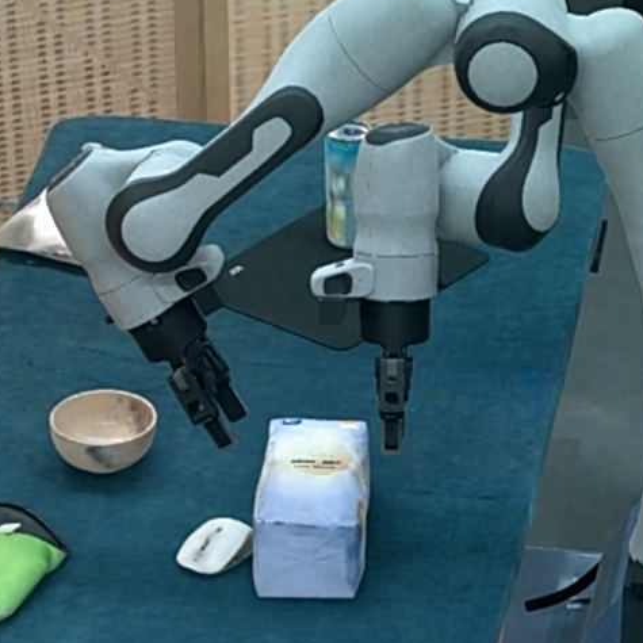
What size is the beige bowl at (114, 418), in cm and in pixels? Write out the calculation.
Actual size ~ 11.3 cm
Edge pixels: (51, 431), (154, 431)
Size in pixels = 154 - 51 = 103 px
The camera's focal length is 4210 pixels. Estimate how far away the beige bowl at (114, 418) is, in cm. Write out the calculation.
Depth = focal length * actual size / size in pixels = 4210 * 11.3 / 103 = 461.9 cm
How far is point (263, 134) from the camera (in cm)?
421.2
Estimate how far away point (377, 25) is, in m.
4.183
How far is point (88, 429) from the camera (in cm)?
471.7
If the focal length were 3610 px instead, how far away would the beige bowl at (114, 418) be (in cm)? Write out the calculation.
Depth = focal length * actual size / size in pixels = 3610 * 11.3 / 103 = 396.0 cm
